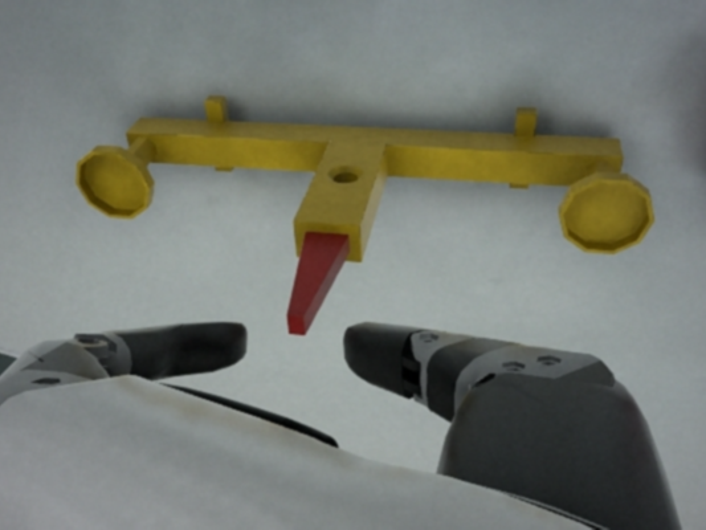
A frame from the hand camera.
What is the true 3D distance from the spot at x=415, y=264 to the beam at x=602, y=202 (centimeters)? -> 8.5 centimetres
What's the z-distance of the beam at x=602, y=202 from the camera (centimeters)? -> 20.2 centimetres
How far away does the spot at x=566, y=411 sit from the point where this was shot (centimeters)? -> 11.3 centimetres
Camera distance of the spot at x=195, y=478 (centimeters)? -> 7.3 centimetres
Taking depth into account, what's the distance between the spot at x=216, y=243 and the spot at x=313, y=102 (centimeters)? -> 7.3 centimetres
